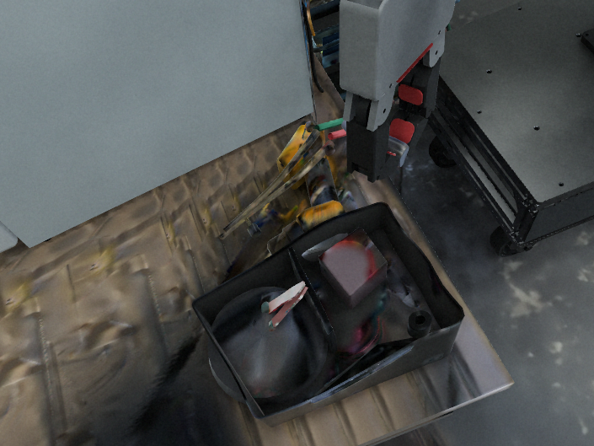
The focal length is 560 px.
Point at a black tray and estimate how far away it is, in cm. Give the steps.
Pixel: (377, 328)
Edges: (208, 360), (433, 269)
Span in the image = √((433 − 208)² + (360 − 269)²) = 243 px
Real span ≈ 33.6 cm
Depth = focal length × real span ÷ span in the image = 560 × 33.6 ÷ 243 = 77.4 cm
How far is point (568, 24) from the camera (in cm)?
128.1
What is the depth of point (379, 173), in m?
0.716
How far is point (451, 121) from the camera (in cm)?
138.3
